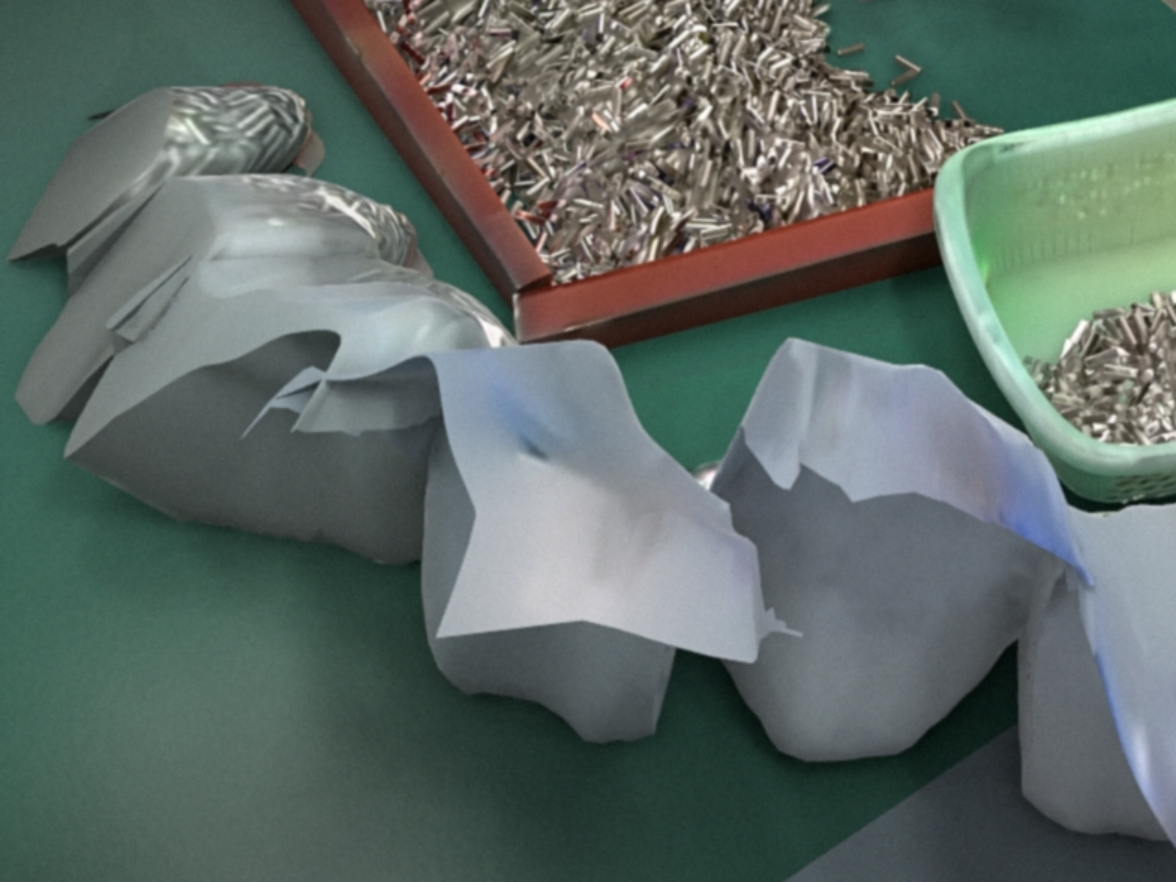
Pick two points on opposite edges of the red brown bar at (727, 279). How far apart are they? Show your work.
True size ≈ 4.0 cm
Edges: (719, 243), (737, 316)
Apparent size = √((737 - 719)² + (316 - 243)²) = 75 px
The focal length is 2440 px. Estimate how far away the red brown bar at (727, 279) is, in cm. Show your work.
Depth = focal length × true size / apparent size = 2440 × 4.0 / 75 = 130.1 cm
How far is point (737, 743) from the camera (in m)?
1.134
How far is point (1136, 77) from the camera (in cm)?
144.1
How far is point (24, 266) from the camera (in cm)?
128.1
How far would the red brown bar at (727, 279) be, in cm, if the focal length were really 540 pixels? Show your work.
Depth = focal length × true size / apparent size = 540 × 4.0 / 75 = 28.8 cm
